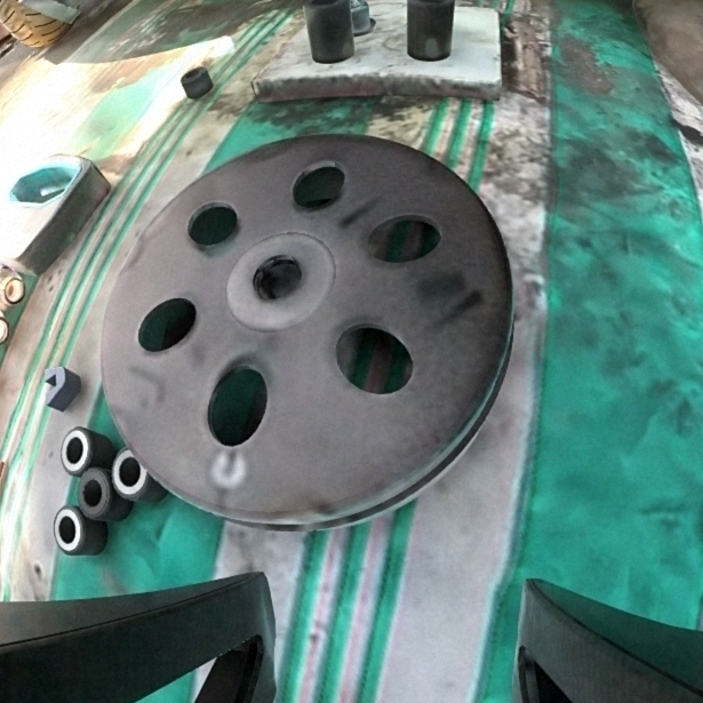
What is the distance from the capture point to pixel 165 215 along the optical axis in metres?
0.145

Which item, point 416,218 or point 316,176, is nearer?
point 416,218

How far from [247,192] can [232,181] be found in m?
0.010

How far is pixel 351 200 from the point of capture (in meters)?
0.131

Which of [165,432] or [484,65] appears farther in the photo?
[484,65]

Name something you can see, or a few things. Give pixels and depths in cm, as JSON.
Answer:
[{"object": "grey clutch bell", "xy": [282, 318], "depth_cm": 11.6}, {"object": "flat whitish slab", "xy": [293, 70], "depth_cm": 20.6}, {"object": "roller weight", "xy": [70, 534], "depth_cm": 13.4}, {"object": "dark grey hollow cylinder", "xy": [327, 7], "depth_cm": 17.1}]

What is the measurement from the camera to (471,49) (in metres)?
0.199

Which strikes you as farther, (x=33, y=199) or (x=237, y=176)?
(x=33, y=199)

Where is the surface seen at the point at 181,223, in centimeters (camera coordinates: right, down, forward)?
(-6.1, -4.5, 14.1)

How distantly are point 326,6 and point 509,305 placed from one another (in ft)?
0.606

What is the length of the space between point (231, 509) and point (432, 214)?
0.325 feet

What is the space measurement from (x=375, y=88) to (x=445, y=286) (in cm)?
15.3

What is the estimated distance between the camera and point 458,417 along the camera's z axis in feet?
0.326

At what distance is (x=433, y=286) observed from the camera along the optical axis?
0.114 m

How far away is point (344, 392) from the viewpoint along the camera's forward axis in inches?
4.20

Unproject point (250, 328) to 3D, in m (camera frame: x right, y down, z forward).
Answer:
(-0.028, -0.006, 0.119)

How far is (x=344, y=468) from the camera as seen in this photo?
0.326 feet

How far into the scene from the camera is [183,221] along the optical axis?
142 millimetres
